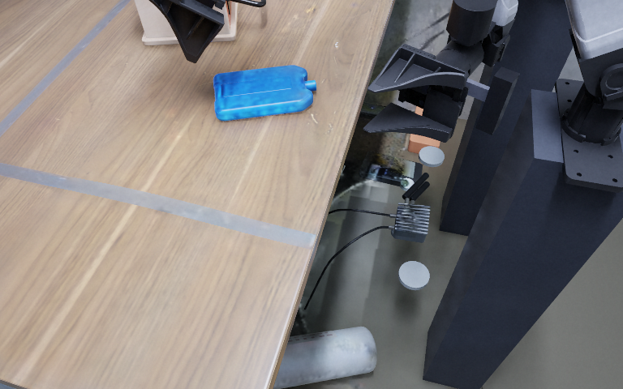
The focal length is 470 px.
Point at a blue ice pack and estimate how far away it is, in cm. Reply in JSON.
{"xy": [234, 100], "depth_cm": 63.9}
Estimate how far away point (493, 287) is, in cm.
83.6
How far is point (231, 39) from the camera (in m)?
0.758
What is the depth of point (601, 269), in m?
1.462
